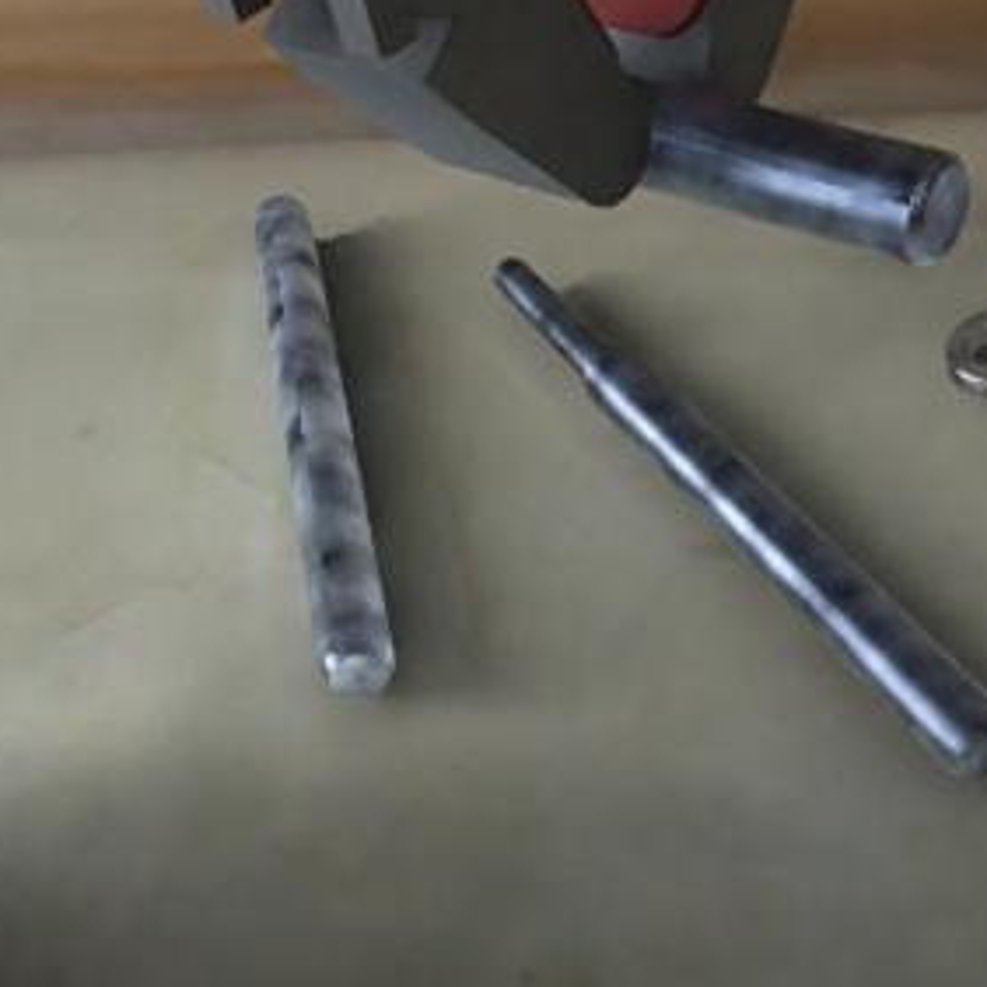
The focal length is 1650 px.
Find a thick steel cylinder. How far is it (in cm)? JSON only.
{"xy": [743, 148], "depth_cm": 25.6}
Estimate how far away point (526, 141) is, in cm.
24.3
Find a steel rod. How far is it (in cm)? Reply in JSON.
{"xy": [967, 708], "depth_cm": 23.4}
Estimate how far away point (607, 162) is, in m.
0.259
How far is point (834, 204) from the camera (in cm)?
24.9
